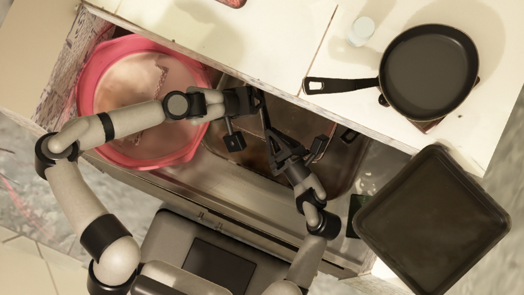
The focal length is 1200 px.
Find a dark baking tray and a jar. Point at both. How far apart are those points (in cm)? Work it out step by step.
Dark baking tray: at (438, 228), depth ≈ 249.7 cm
Jar: at (356, 41), depth ≈ 249.3 cm
Gap in the image plane ≈ 42.5 cm
Depth gap = 249.7 - 249.3 = 0.4 cm
Straight-line distance = √(gap in the image plane² + depth gap²) = √(42.5² + 0.4²) = 42.5 cm
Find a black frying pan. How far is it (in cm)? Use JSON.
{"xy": [427, 88], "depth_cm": 250.0}
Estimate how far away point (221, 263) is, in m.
3.50
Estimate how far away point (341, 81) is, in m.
2.45
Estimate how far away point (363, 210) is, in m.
2.49
